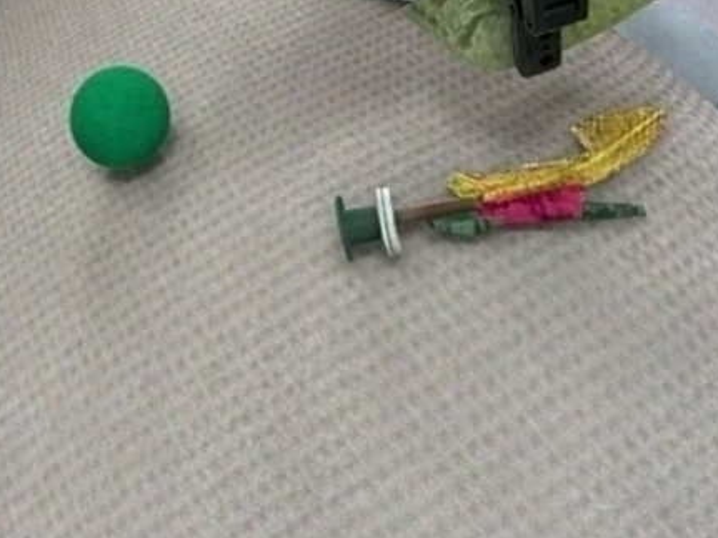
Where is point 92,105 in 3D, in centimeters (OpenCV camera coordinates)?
(-15.6, -9.1, 36.1)

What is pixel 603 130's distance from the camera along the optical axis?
13.85 inches

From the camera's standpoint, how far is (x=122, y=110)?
36.3 cm

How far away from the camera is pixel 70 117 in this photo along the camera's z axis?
1.222 ft

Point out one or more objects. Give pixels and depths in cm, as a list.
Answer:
- green ball (134,102): 36.6 cm

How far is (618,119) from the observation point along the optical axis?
356mm

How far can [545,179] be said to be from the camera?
0.338 meters

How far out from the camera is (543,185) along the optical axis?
0.335 meters

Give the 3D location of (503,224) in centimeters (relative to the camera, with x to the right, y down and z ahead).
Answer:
(7.3, -2.2, 33.1)

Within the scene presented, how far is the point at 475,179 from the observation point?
343 mm

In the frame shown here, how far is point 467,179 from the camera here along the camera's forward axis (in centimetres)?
34.3
